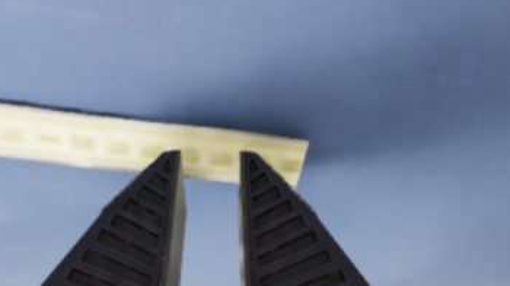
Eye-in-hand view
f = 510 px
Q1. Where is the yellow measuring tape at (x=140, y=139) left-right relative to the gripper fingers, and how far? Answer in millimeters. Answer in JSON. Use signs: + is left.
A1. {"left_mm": 20}

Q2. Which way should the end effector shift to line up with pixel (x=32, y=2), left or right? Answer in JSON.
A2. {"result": "left"}

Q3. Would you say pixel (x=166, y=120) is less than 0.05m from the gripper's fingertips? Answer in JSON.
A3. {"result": true}

